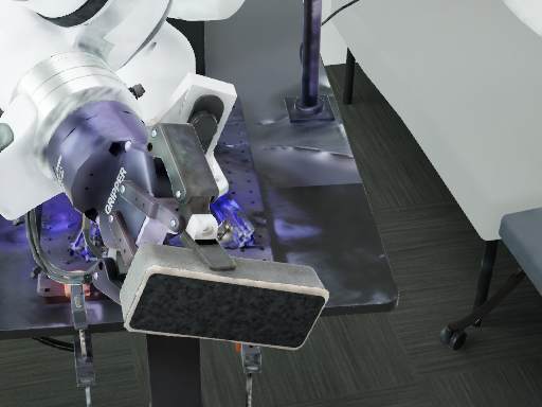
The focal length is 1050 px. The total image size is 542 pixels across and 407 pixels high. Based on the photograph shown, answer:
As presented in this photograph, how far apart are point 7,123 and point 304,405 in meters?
1.577

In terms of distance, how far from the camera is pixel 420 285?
2540mm

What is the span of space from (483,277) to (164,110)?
167.1 centimetres

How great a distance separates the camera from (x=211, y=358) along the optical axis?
7.621 feet

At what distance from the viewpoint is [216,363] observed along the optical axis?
231.3cm

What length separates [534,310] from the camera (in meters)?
2.485

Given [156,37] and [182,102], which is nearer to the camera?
[182,102]

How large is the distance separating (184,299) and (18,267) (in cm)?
78.6

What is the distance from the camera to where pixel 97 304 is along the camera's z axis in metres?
1.316

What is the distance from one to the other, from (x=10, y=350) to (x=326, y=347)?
2.317 feet

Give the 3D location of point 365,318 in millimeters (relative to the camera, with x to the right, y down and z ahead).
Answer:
(221, 268, 2442)

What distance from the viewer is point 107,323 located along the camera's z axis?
1.291 meters

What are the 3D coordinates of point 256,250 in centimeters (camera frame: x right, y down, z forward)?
(-1.9, 6.2, 138.7)

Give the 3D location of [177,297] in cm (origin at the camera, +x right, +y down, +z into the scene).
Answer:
(-5.7, 5.7, 63.3)

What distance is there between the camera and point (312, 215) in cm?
147.1

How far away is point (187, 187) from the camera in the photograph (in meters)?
0.652

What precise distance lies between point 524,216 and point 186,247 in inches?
61.31

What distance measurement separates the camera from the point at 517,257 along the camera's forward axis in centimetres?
207.1

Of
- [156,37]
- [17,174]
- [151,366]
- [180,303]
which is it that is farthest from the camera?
[151,366]

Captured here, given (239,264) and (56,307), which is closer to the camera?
(239,264)

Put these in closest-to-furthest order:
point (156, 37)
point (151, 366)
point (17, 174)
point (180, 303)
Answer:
point (180, 303) → point (17, 174) → point (156, 37) → point (151, 366)

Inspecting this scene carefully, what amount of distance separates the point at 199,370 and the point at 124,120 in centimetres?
80.8

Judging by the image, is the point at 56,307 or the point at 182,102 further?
the point at 56,307
